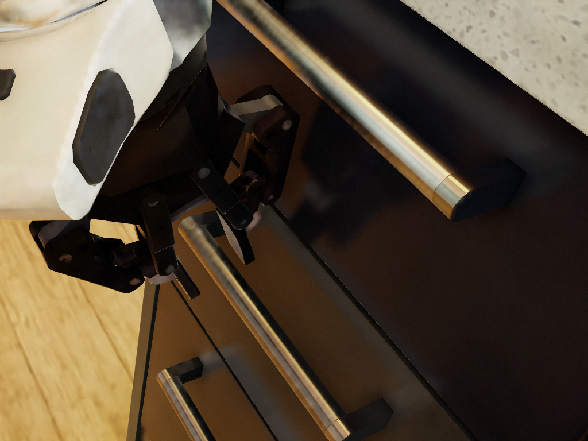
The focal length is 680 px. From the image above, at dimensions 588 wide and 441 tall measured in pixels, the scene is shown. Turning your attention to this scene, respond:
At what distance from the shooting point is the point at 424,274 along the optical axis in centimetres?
30.6

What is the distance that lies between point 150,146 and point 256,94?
0.091 m

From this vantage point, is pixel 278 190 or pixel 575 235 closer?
pixel 575 235

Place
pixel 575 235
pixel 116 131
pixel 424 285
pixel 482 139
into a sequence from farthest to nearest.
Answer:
1. pixel 424 285
2. pixel 482 139
3. pixel 575 235
4. pixel 116 131

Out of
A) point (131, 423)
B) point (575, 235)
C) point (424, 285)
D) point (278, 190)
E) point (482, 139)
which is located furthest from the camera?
point (131, 423)

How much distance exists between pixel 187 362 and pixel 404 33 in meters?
0.339

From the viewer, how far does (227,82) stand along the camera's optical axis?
0.408 meters

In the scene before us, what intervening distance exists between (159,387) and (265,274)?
26.3 cm

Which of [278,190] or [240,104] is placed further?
[278,190]

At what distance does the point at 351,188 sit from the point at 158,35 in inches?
5.89

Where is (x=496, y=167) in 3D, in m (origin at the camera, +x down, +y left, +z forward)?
(-0.019, -0.074, 0.247)

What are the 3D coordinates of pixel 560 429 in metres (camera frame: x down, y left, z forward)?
(0.081, -0.103, 0.263)

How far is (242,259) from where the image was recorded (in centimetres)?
39.1

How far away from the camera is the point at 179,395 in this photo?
1.668 ft

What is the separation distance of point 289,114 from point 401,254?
84 mm

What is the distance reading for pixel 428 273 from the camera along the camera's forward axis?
0.303m

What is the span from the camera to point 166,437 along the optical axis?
2.119 feet

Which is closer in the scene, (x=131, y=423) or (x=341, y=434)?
(x=341, y=434)

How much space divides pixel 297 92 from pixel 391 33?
76 millimetres

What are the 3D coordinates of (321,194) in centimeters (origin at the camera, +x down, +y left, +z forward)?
(-1.4, -1.5, 35.6)

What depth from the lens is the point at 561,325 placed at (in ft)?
0.826

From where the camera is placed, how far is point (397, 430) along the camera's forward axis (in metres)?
0.348

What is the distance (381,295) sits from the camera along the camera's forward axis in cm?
33.5
